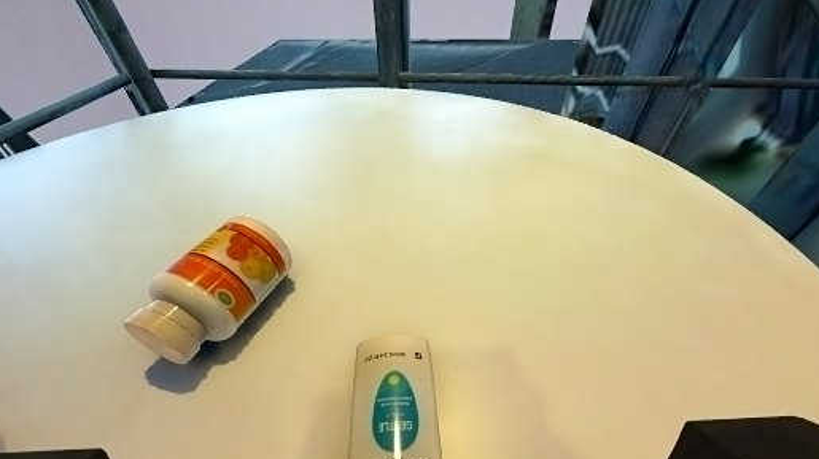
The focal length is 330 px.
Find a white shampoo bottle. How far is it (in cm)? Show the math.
Location: (380, 408)
Opposite edges: (348, 443), (438, 433)
Apparent size = √((438 − 348)² + (443 − 433)²) = 91 px
Physical size ≈ 4.4 cm
Depth = focal length × physical size / apparent size = 330 × 4.4 / 91 = 16.0 cm
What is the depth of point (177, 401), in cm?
19.9
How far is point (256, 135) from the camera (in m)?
0.475
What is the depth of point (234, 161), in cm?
41.9
